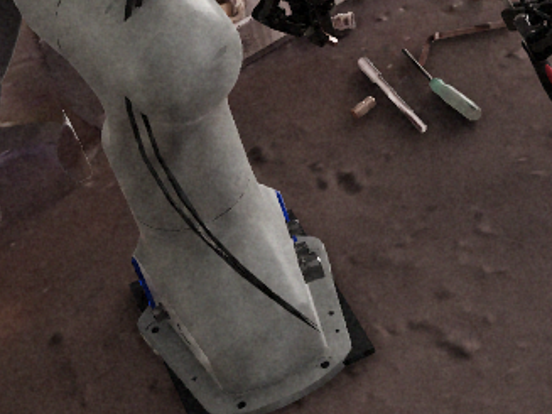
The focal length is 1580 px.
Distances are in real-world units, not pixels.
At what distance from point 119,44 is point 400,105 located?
490 mm

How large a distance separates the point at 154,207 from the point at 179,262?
0.199 feet

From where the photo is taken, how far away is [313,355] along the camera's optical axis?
4.498 feet

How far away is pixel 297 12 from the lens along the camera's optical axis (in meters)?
1.567

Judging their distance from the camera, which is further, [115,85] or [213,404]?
[213,404]

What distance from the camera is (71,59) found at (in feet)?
4.002

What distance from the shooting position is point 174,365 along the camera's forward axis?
141.2cm

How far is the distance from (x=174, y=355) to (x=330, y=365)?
0.147 m

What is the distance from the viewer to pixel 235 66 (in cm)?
118.0

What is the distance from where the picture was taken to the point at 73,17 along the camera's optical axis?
3.916 feet

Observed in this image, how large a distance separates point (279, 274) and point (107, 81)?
266mm

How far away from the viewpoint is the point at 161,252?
1.363 meters

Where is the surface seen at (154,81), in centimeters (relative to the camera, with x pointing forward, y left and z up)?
(114.6, 8.8, 9.0)

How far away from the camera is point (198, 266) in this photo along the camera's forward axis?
1351mm

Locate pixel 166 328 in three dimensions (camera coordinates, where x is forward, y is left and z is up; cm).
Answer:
(144.5, 10.0, -11.1)

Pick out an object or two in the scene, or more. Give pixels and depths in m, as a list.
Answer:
- green screwdriver (468,108): 1.543 m
- steel rod (409,115): 1.569 m
